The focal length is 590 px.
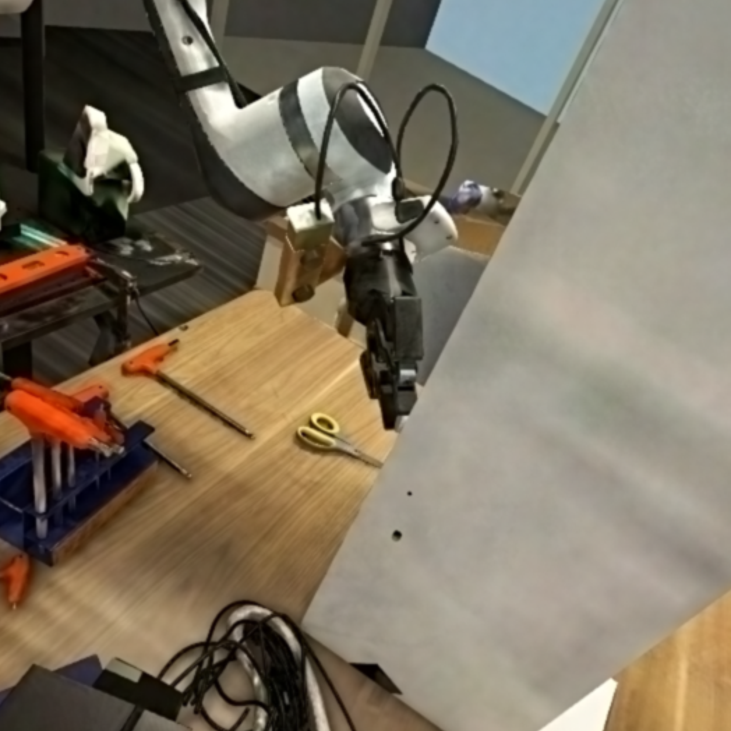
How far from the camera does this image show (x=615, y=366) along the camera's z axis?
1.337ft

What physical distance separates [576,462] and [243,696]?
1.554 feet

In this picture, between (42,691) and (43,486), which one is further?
(43,486)

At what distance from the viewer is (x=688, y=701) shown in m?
0.823

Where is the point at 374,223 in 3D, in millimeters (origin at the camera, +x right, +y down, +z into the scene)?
(11, -138, 602)

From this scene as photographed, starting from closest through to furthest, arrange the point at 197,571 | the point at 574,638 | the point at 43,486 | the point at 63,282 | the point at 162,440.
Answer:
the point at 574,638 → the point at 43,486 → the point at 197,571 → the point at 162,440 → the point at 63,282

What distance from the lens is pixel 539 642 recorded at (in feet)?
1.791

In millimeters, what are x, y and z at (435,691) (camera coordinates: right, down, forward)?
(83, 386, 655)

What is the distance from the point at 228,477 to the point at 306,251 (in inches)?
17.54

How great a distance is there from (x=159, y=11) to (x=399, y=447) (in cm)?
43.6

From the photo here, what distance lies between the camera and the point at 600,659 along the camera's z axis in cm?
51.7

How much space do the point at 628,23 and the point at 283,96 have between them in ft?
1.070

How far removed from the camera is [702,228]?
351 millimetres

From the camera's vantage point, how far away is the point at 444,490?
527 mm

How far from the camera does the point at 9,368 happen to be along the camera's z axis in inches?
42.15

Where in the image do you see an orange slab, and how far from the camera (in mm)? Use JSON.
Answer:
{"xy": [56, 268], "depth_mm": 958}

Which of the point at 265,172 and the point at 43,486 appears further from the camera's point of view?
the point at 43,486

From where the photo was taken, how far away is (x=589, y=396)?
1.396 feet
